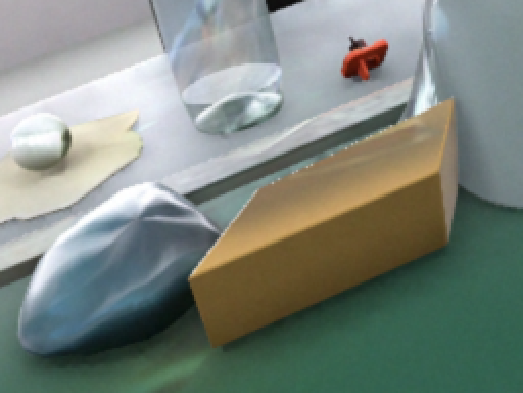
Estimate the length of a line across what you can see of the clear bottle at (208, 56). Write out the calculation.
Real size ≈ 7.8 cm
Edges: (169, 67), (275, 38)
Size in pixels = sqrt((275 - 169)^2 + (67 - 38)^2) = 110 px
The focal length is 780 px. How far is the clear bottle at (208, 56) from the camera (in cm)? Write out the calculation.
Depth = focal length * real size / size in pixels = 780 * 7.8 / 110 = 55.3 cm
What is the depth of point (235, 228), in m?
0.37
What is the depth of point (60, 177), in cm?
57.9
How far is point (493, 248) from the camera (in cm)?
38.1
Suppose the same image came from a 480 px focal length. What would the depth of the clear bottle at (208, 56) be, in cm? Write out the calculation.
Depth = focal length * real size / size in pixels = 480 * 7.8 / 110 = 34.0 cm
